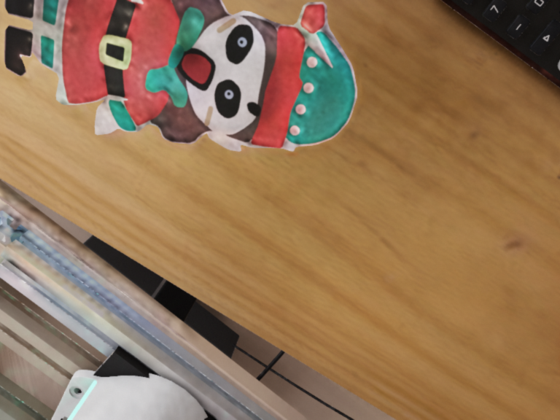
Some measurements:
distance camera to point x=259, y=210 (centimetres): 26.6
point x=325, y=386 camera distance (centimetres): 150.7
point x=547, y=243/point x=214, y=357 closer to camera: point x=547, y=243
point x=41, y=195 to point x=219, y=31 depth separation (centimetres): 4.8
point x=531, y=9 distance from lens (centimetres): 19.7
